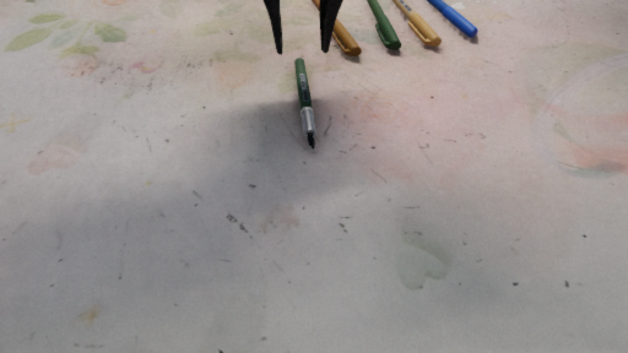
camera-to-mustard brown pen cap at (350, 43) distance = 404 mm
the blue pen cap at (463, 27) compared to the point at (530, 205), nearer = the point at (530, 205)
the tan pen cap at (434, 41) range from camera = 418 mm
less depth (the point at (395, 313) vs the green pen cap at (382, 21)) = the point at (395, 313)
